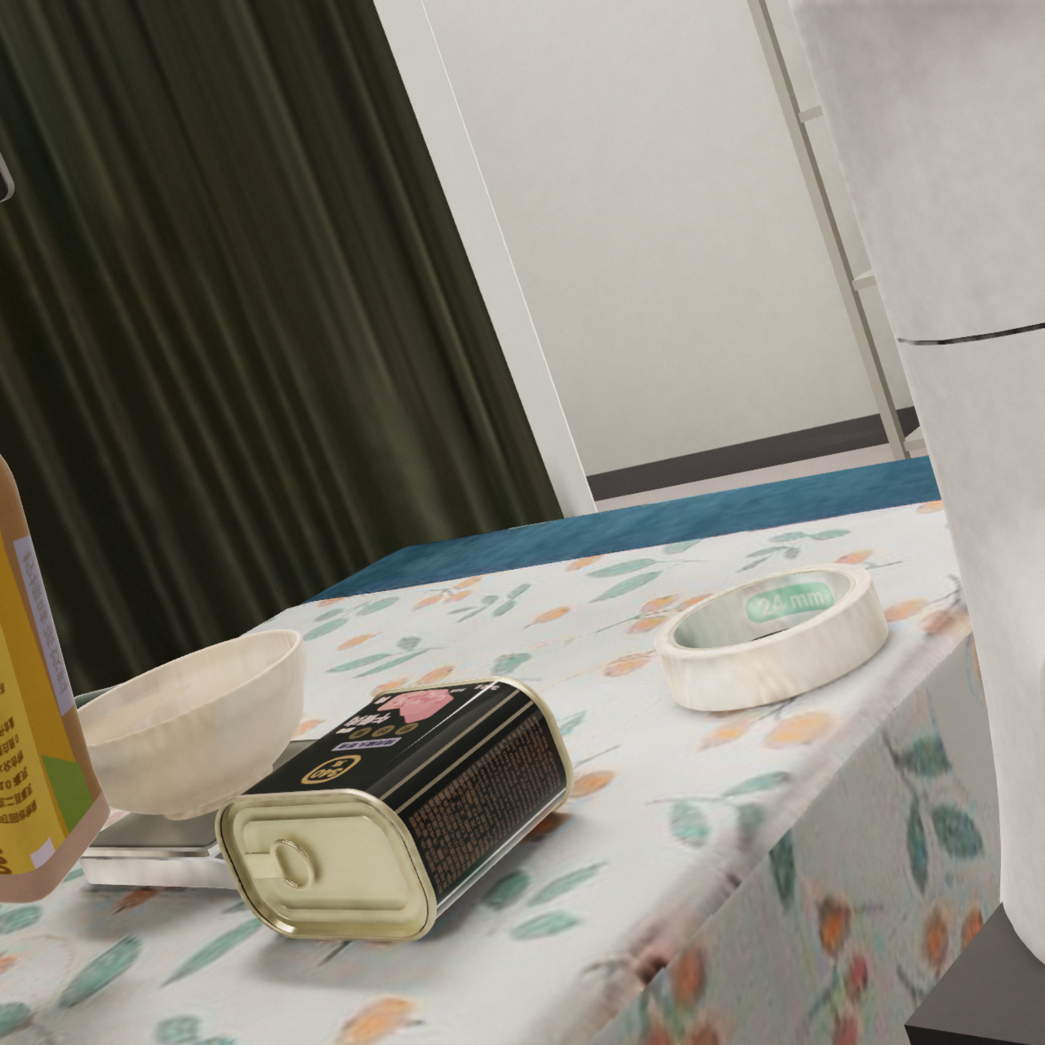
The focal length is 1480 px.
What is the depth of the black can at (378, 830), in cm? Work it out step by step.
Real size ≈ 12.9 cm
Opposite edges: (256, 916), (550, 710)
Apparent size = sqrt((550 - 256)^2 + (916 - 710)^2) = 359 px
Distance = focal length * real size / apparent size = 1480 * 12.9 / 359 = 53.2 cm
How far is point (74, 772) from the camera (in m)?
0.534
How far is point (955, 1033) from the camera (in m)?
0.303
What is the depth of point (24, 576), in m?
0.505
